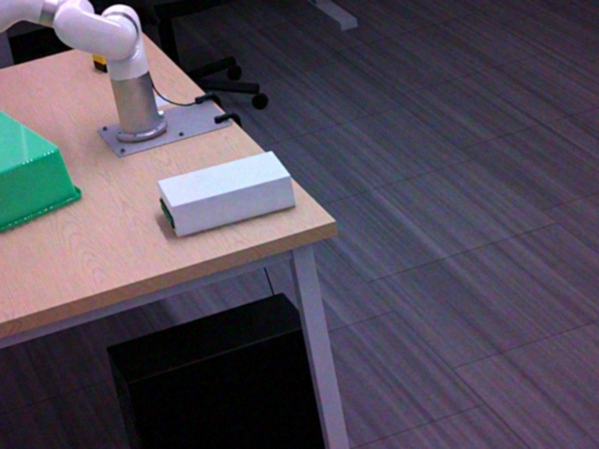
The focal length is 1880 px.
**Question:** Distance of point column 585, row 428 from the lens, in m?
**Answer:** 4.41m.

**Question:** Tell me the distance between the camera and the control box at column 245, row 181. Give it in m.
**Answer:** 3.99m.

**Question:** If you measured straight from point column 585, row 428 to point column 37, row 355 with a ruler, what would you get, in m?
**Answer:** 1.63m.

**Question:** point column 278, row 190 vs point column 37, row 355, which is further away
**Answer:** Point column 37, row 355.

